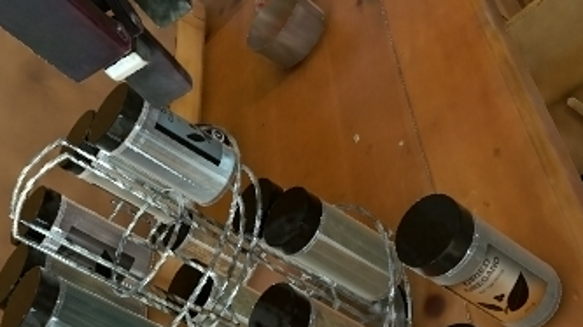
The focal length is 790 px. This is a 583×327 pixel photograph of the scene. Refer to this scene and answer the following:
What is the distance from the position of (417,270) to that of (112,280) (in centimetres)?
19.3

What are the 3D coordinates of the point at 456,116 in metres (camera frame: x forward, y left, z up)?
(0.605, -0.122, 0.036)

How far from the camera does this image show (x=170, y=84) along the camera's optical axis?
0.338 m

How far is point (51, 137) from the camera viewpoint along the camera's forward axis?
790 mm

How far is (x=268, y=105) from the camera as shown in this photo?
2.784ft

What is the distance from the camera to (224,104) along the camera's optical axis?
0.939m

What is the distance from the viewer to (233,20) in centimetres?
105.1

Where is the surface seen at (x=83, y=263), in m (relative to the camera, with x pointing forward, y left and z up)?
(0.512, 0.138, -0.066)

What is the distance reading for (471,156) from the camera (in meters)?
0.571

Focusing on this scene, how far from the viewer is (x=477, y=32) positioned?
0.635m

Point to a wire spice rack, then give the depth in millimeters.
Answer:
(394, 326), 527 millimeters

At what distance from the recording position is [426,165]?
604 mm
